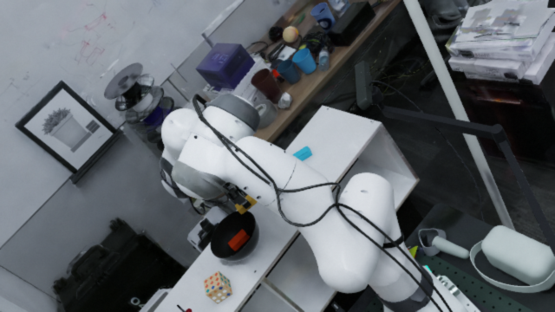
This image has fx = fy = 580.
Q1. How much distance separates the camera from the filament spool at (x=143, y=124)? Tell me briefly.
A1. Roughly 2.44 m.

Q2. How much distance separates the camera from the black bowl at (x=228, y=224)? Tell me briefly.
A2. Roughly 1.85 m.

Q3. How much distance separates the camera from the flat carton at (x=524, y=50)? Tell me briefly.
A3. Roughly 1.92 m.

